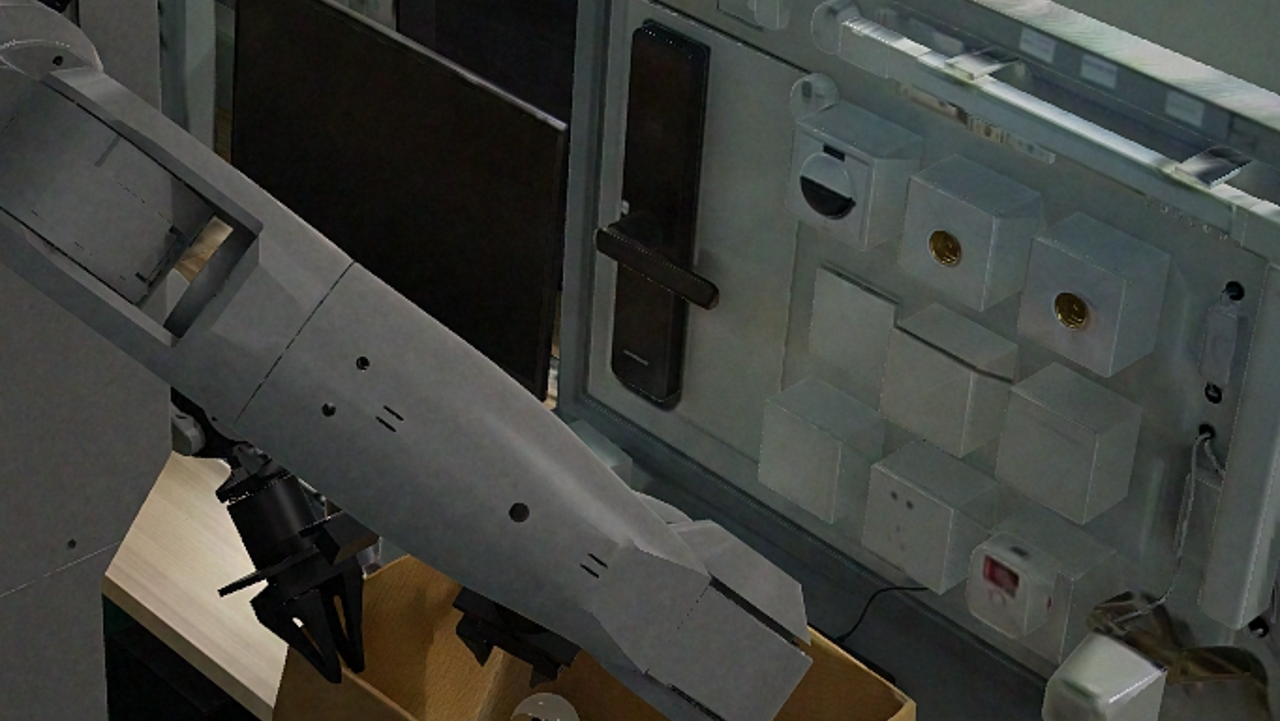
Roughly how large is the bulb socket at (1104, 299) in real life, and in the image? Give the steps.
Actual size ≈ 10.9 cm
Endpoints: (1026, 263), (1157, 324)
Size in pixels = sqrt((1157 - 1026)^2 + (324 - 263)^2) = 145 px
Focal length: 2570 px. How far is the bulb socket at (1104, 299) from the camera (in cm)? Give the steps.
Depth = focal length * actual size / size in pixels = 2570 * 10.9 / 145 = 193.2 cm
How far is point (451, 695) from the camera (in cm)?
212.4
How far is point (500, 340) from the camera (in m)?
2.558
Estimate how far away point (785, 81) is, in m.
2.167
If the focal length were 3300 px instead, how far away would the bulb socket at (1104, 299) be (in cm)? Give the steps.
Depth = focal length * actual size / size in pixels = 3300 * 10.9 / 145 = 248.1 cm
